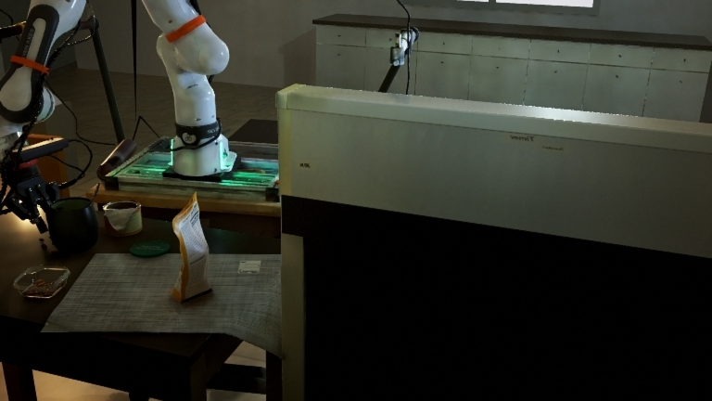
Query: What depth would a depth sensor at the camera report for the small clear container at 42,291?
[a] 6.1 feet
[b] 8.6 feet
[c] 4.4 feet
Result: [c]
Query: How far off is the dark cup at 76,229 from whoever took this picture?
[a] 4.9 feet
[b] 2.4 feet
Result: [a]
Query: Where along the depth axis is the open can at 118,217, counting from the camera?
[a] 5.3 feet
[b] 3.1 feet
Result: [a]
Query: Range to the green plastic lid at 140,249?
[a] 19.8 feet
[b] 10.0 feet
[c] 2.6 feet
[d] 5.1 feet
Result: [d]
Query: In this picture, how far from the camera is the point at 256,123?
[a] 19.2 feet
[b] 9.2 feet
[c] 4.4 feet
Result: [b]
